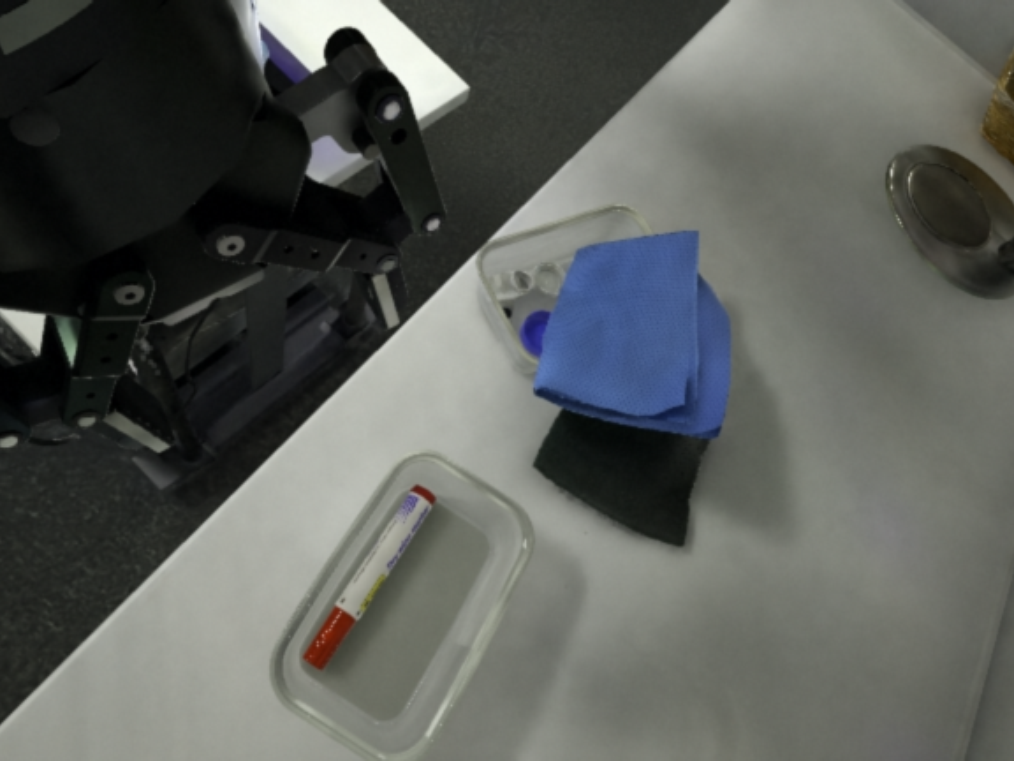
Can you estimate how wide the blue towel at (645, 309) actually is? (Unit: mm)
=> ~134 millimetres.
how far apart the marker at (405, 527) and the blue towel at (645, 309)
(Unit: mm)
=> ~252 millimetres.
